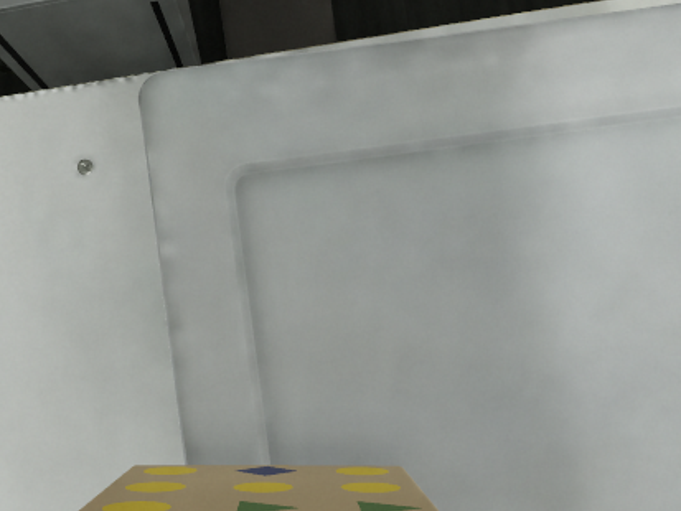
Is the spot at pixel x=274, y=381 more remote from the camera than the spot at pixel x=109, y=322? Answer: no
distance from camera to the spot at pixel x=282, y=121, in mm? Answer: 229 mm
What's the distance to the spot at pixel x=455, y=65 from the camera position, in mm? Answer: 232 mm
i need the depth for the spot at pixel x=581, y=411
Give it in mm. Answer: 227 mm
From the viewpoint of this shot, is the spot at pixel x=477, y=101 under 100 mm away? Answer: no
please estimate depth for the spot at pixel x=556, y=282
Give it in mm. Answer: 230 mm
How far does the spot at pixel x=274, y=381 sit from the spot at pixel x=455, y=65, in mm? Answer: 93 mm
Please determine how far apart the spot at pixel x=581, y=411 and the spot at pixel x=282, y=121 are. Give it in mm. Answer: 105 mm
